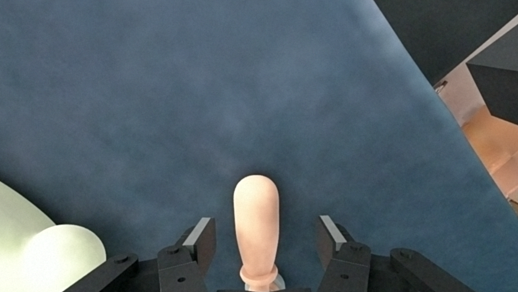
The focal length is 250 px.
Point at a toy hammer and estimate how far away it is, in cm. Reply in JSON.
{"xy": [258, 227], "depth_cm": 14.5}
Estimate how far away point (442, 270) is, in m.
0.087
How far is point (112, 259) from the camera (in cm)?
9.8
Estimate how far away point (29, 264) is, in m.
0.144
